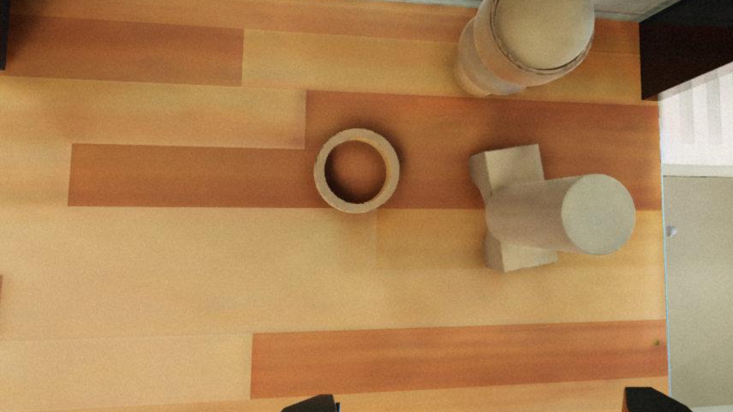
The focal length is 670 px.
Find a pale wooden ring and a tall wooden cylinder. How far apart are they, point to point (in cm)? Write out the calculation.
Pale wooden ring: at (366, 206), depth ≈ 32.6 cm
Tall wooden cylinder: at (573, 215), depth ≈ 23.8 cm
Gap across the image ≈ 8.3 cm
Depth gap = 32.6 − 23.8 = 8.8 cm
Distance = √(gap across the image² + depth gap²) = √(8.3² + 8.8²) = 12.1 cm
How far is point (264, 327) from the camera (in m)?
0.324
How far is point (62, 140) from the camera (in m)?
0.314
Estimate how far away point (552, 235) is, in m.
0.249
